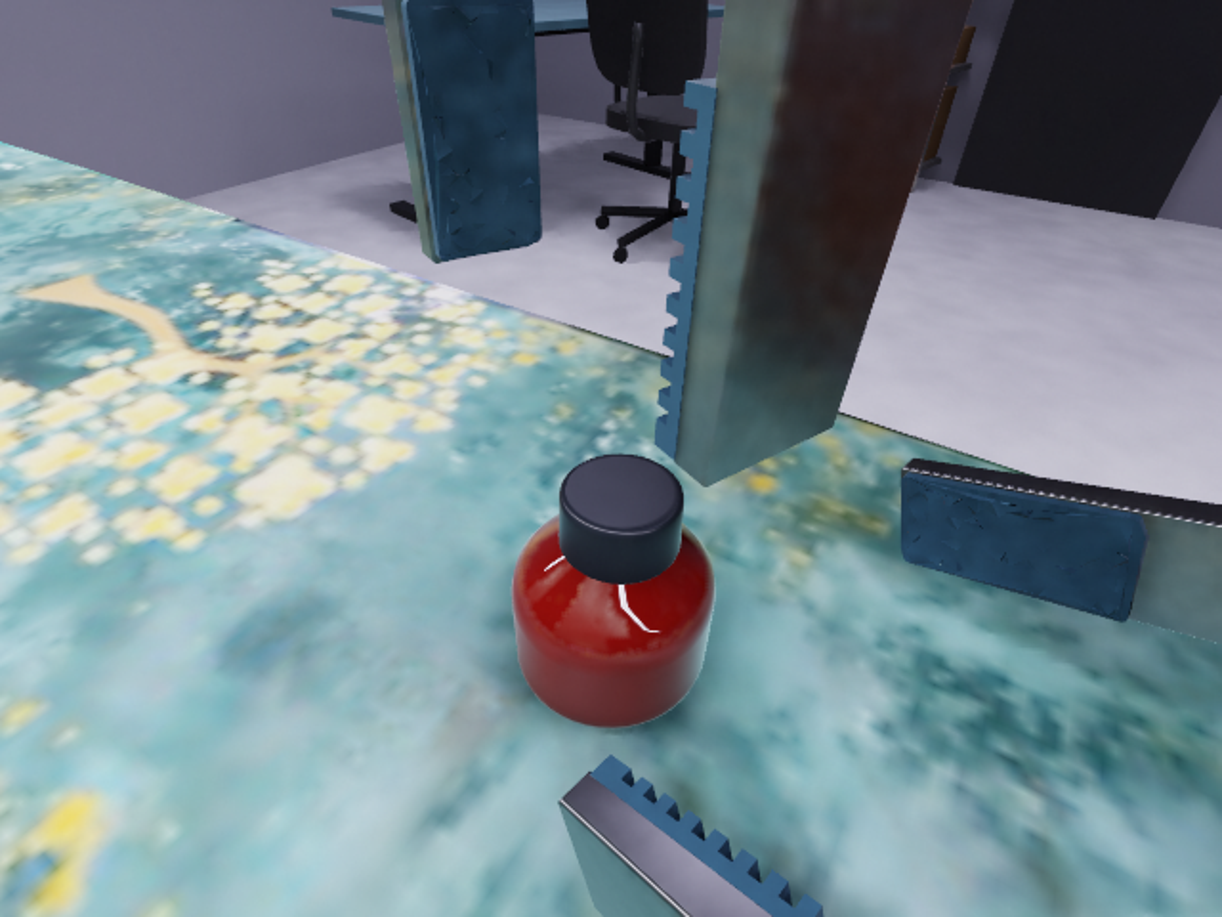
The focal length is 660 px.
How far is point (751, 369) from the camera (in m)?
0.070
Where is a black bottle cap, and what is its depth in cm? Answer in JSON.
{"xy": [621, 495], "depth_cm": 13.1}
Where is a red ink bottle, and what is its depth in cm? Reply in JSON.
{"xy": [629, 673], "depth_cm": 13.2}
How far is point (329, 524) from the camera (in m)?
0.196
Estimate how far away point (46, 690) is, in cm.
15.1
